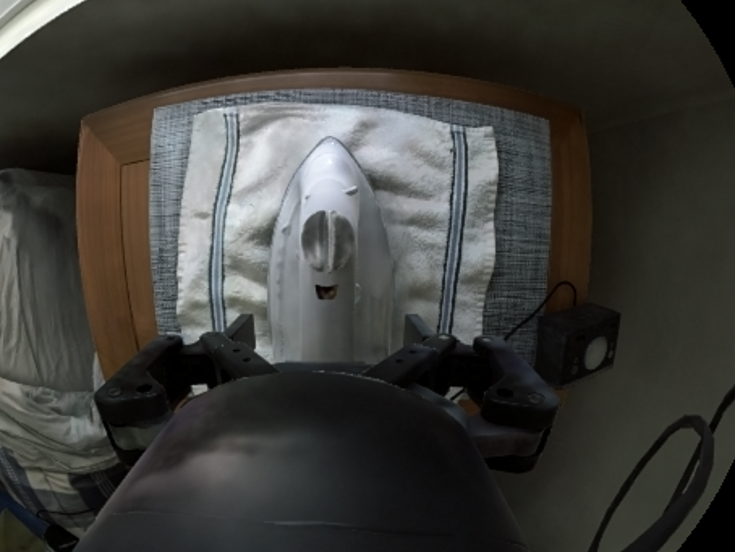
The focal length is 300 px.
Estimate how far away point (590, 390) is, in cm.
49.8
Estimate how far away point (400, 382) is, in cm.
8.2
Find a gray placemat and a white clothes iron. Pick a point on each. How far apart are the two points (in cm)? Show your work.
Gray placemat: pixel (504, 306), depth: about 29.7 cm
White clothes iron: pixel (316, 271), depth: about 15.6 cm
Difference across the image: about 19.9 cm
Depth difference = 29.7 - 15.6 = 14.1 cm
Straight-line distance = sqrt(difference across the image^2 + depth difference^2) = sqrt(19.9^2 + 14.1^2) = 24.4 cm
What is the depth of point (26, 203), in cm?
34.4
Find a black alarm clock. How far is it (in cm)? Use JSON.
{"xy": [593, 347], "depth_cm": 23.4}
